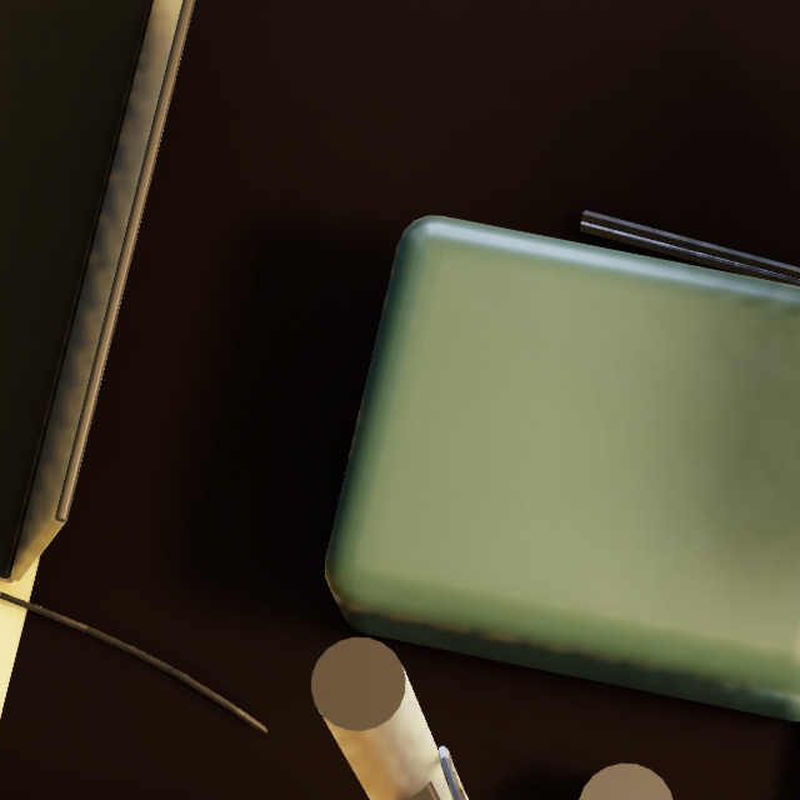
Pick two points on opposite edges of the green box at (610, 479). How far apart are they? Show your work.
Actual size ≈ 22.1 cm
Edges: (572, 676), (655, 257)
Size in pixels = sqrt((655 - 572)^2 + (676 - 257)^2) = 427 px
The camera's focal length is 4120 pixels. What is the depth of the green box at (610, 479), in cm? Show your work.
Distance from the camera = focal length * actual size / size in pixels = 4120 * 22.1 / 427 = 213.2 cm
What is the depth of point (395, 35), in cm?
227.6
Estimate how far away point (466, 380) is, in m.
2.103
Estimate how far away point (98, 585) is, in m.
2.210
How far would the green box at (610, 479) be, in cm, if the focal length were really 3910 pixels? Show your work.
Distance from the camera = focal length * actual size / size in pixels = 3910 * 22.1 / 427 = 202.4 cm
